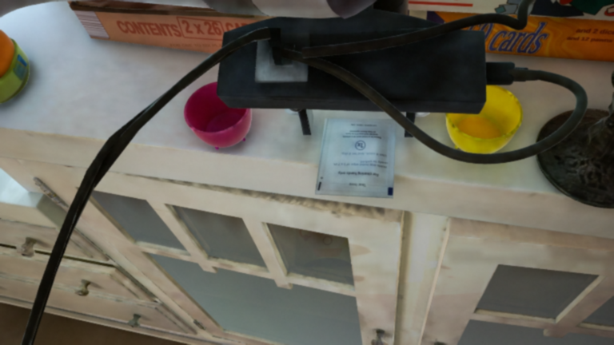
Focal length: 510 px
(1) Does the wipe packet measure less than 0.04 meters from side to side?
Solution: no
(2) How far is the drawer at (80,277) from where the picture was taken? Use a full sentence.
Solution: From the lens, the drawer at (80,277) is about 1.032 meters away.
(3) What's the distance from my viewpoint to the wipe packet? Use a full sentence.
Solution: The range from the camera to the wipe packet is 0.427 meters.
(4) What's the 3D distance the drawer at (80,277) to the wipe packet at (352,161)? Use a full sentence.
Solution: Measured in 3D, the distance from the drawer at (80,277) to the wipe packet at (352,161) is 0.815 meters.
